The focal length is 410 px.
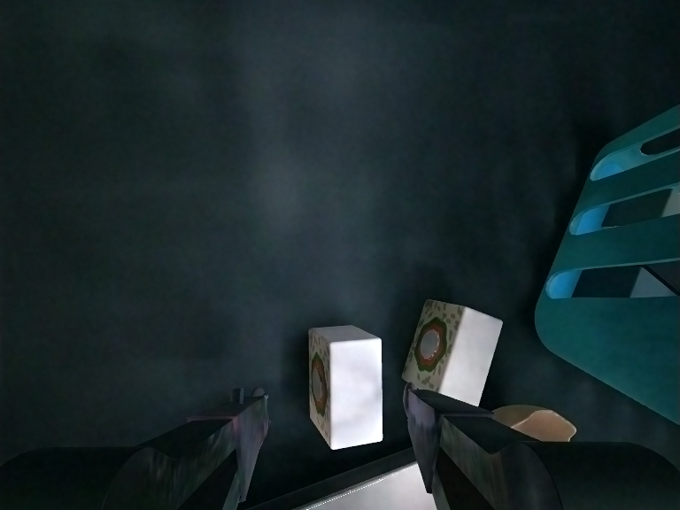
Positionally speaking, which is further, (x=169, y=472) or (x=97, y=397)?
(x=97, y=397)

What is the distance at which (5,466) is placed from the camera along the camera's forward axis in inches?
2.38

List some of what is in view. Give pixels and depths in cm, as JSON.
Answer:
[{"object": "teal basket", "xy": [583, 331], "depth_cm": 16.1}, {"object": "white rectangular block", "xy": [352, 418], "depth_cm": 13.9}]

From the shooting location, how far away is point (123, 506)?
0.06 meters

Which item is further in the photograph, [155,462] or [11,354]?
[11,354]

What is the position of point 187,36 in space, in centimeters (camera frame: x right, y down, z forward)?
(-5.6, -8.0, 14.9)

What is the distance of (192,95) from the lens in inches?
5.89

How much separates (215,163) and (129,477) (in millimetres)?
114

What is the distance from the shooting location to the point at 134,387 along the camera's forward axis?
0.14m

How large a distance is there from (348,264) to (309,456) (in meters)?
0.08

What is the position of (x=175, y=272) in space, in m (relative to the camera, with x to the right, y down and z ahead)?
(-0.060, 0.006, 0.148)

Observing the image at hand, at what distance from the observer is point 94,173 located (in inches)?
5.49

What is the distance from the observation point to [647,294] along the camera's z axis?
18.2 cm

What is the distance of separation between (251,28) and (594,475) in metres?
0.17

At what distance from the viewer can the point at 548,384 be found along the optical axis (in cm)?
20.5

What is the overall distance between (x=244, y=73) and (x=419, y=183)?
85 mm

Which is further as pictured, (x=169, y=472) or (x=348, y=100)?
(x=348, y=100)

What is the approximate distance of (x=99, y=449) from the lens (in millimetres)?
64
